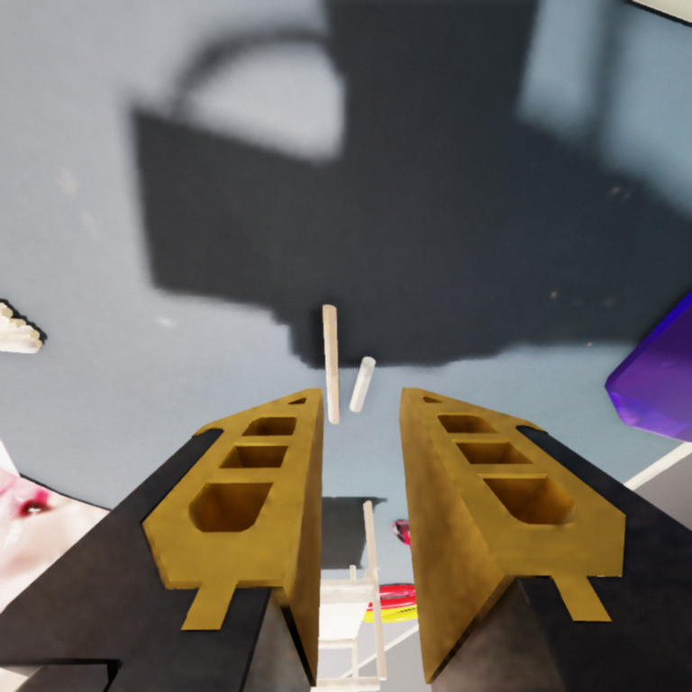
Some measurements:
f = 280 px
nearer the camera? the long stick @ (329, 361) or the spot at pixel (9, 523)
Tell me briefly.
The long stick @ (329, 361).
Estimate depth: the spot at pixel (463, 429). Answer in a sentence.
It's 2.8 inches away.
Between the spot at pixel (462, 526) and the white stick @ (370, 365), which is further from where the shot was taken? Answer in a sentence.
My answer is the white stick @ (370, 365).
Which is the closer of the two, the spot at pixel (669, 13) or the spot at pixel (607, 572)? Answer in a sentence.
Pretty sure it's the spot at pixel (607, 572).
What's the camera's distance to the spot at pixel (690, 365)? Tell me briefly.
About 5.8 inches from the camera.
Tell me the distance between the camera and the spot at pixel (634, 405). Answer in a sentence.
Its depth is about 6.5 inches.
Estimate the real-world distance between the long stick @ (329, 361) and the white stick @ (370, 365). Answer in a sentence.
It's about 0.8 inches.
